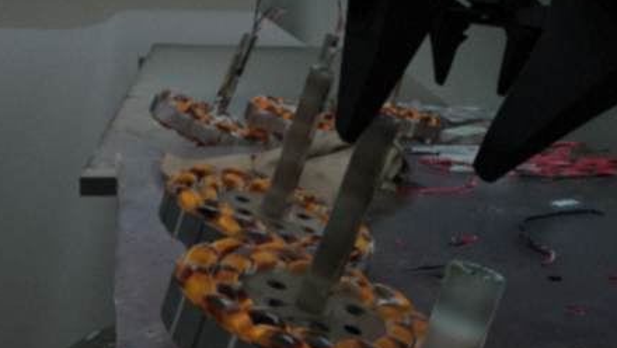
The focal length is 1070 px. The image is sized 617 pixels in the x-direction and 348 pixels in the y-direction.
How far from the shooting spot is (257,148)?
98.7 centimetres

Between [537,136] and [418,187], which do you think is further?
[418,187]

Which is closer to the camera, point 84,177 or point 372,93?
point 372,93

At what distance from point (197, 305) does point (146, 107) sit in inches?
38.92

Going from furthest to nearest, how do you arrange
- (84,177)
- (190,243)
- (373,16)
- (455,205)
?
(84,177) > (455,205) > (190,243) > (373,16)

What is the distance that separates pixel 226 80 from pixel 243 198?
444 mm

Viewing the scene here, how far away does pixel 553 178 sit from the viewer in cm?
89.0

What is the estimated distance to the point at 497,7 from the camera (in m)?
1.199

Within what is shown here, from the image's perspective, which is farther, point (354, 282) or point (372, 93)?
point (354, 282)

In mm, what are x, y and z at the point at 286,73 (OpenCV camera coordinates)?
(-35, -163, 1743)

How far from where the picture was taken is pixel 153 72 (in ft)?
5.627

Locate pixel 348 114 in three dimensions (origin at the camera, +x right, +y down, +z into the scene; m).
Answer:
(0.012, -0.018, 0.330)

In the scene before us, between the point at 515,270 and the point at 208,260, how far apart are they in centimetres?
24.9

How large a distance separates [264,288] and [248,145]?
0.562 metres

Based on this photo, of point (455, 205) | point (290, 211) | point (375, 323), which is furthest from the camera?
point (455, 205)

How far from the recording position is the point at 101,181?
1005mm

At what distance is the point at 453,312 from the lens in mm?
254

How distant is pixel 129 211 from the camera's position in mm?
763

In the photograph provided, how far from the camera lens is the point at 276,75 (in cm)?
172.3

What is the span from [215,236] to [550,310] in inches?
7.33

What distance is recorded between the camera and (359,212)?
44.5cm

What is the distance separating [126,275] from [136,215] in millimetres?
135

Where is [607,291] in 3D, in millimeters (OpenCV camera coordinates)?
(174, 68, 608)
